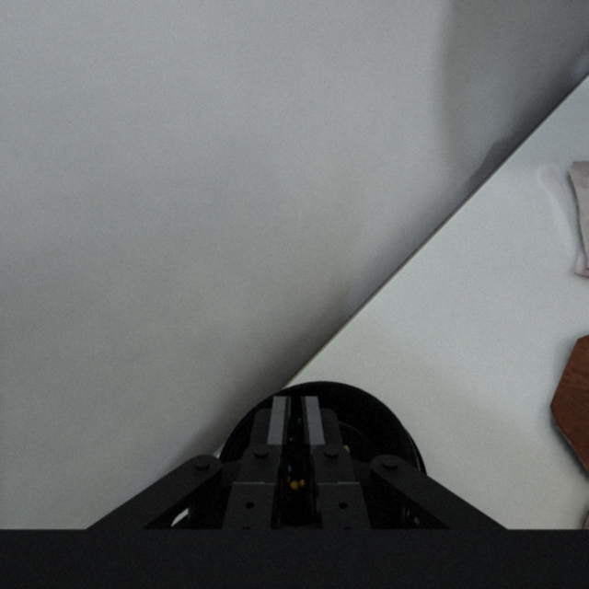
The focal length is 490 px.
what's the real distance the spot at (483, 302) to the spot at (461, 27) Straight line: 0.161 meters.
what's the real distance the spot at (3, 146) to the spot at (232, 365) Straight line: 0.153 meters.
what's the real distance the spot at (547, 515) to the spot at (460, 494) Straight line: 0.038 meters.
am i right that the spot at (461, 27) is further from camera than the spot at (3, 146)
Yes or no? Yes.
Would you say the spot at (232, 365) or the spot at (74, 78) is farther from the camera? I think the spot at (232, 365).
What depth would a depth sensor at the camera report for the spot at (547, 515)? Roughly 0.229 meters.
